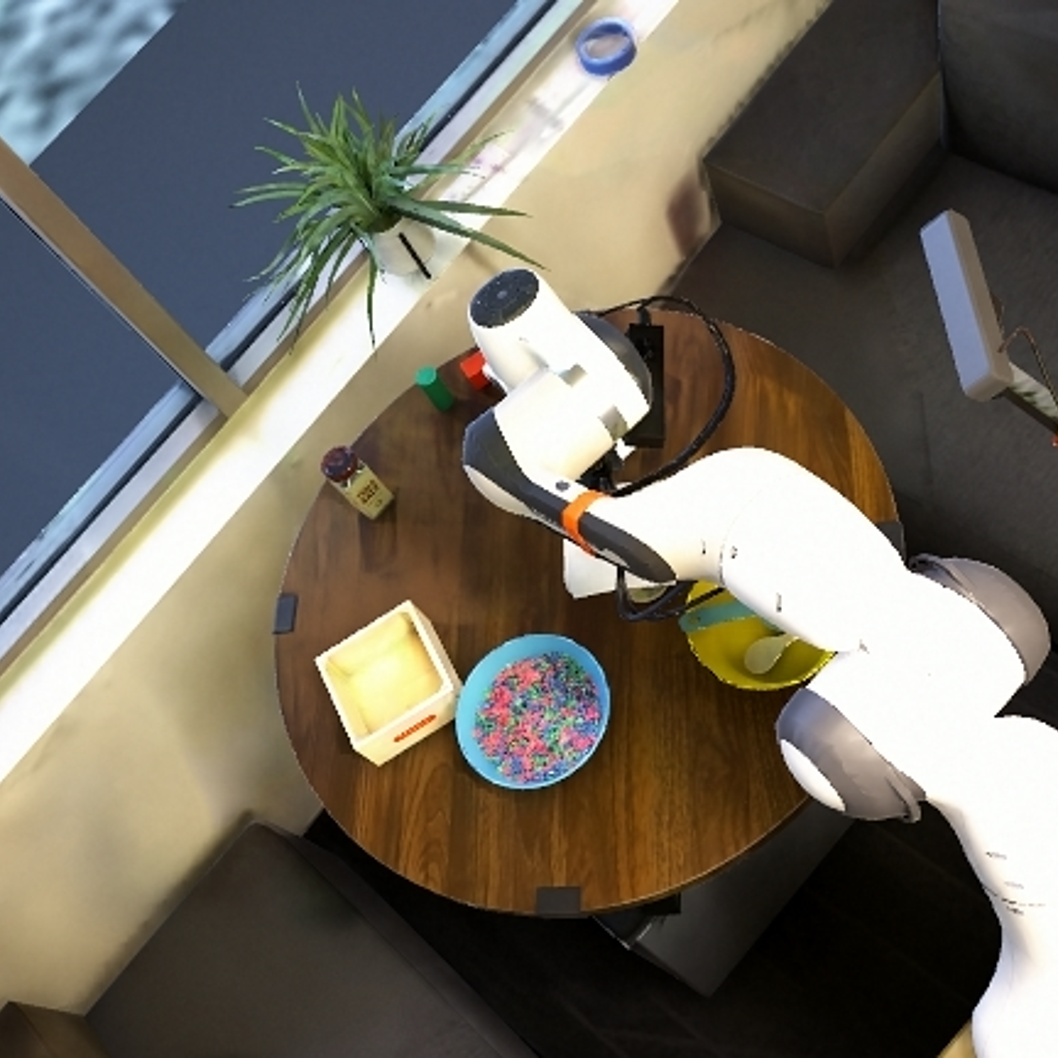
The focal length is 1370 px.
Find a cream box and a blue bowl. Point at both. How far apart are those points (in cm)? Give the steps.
Cream box: at (390, 669), depth ≈ 162.2 cm
Blue bowl: at (547, 642), depth ≈ 151.6 cm
Gap across the image ≈ 19.3 cm
Depth gap = 162.2 - 151.6 = 10.6 cm
Straight-line distance = sqrt(gap across the image^2 + depth gap^2) = sqrt(19.3^2 + 10.6^2) = 22.0 cm
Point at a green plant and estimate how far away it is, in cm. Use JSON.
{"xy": [402, 228], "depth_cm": 206.7}
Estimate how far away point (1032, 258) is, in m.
2.378
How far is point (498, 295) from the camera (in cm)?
120.2
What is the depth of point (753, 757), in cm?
144.8
